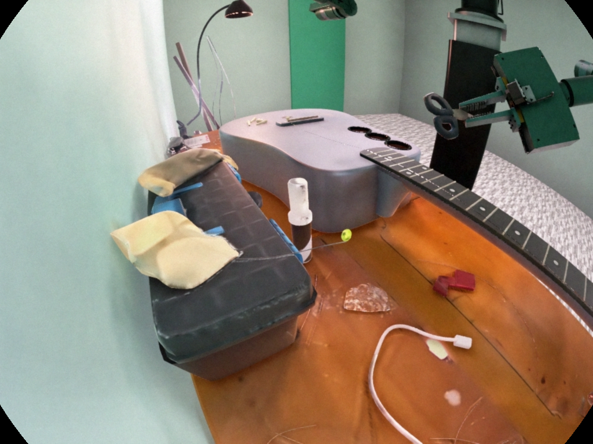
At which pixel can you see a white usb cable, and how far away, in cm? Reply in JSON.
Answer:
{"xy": [464, 342], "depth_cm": 18.1}

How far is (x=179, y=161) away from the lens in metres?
0.247

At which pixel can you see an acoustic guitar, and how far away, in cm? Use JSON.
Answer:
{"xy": [363, 191], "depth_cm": 30.2}

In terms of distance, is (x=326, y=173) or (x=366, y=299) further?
(x=326, y=173)

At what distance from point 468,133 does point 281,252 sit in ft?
1.890

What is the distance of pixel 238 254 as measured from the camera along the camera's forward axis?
0.546ft

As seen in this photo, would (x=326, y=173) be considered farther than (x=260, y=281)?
Yes

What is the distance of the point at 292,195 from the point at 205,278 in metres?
0.119

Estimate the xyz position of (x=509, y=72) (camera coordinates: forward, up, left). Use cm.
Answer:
(19.4, 21.1, -30.1)

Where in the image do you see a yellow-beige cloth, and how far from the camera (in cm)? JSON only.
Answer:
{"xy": [179, 170], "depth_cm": 24.2}

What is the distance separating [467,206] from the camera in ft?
0.662

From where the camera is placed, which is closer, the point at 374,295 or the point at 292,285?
the point at 292,285

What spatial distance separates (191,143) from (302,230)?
60.7cm

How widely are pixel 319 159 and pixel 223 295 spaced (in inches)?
8.65

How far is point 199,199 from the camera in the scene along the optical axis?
0.227m

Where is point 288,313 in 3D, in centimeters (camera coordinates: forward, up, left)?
(14.9, -6.0, 0.5)

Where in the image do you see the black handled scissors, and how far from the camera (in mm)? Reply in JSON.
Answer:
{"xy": [448, 117], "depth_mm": 254}

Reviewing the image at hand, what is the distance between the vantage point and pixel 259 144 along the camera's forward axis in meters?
0.376

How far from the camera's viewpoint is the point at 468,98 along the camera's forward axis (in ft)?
1.362

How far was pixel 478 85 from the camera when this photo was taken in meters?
0.380

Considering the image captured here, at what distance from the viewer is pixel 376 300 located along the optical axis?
24.0cm

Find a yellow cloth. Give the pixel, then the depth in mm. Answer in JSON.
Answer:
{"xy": [165, 232], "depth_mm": 162}
